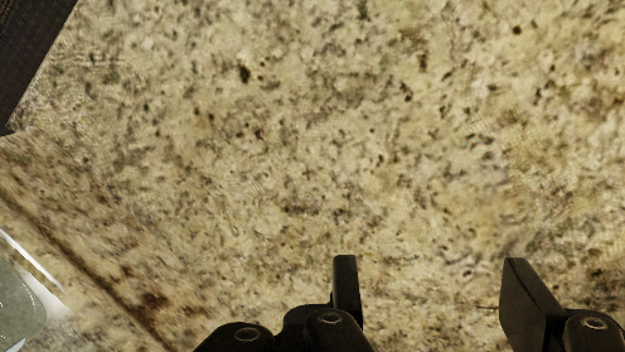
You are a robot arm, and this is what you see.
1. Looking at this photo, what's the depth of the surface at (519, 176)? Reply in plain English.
It's about 36.6 cm away.
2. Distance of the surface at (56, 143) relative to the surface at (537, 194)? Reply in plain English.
Estimated: 37.3 cm.
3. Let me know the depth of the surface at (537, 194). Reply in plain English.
36.6 cm.
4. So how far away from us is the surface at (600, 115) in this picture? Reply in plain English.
Around 34.2 cm.
